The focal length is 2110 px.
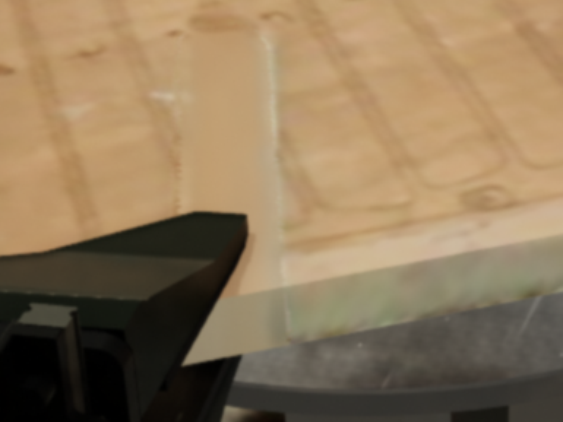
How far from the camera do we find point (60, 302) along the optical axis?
0.388 meters

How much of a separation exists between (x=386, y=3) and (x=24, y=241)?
0.459 feet

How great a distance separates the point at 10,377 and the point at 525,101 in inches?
7.16

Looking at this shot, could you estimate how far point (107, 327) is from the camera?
0.379m

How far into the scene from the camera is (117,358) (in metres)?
0.375

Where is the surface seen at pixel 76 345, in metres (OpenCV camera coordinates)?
(-0.036, 0.024, 0.372)

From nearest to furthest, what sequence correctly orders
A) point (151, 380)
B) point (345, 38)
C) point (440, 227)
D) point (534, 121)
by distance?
point (151, 380), point (440, 227), point (534, 121), point (345, 38)

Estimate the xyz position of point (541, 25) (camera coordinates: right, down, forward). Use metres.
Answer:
(0.066, -0.047, 0.536)

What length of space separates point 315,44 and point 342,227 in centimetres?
9.1

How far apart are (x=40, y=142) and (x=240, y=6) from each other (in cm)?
8.4

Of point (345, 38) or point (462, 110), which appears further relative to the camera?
point (345, 38)

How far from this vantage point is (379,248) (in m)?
0.448

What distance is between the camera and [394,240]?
450mm

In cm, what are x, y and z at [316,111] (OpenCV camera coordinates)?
(0.8, -2.4, 50.3)

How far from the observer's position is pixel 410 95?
0.508 metres

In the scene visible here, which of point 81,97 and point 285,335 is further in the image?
point 81,97

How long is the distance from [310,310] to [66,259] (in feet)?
0.172

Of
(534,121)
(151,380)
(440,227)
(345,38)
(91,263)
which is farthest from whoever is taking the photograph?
(345,38)

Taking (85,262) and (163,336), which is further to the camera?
(85,262)

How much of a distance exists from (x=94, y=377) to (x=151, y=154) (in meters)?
0.120

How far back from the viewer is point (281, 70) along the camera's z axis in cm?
52.3

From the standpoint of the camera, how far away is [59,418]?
1.215ft

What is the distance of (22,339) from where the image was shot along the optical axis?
0.363m
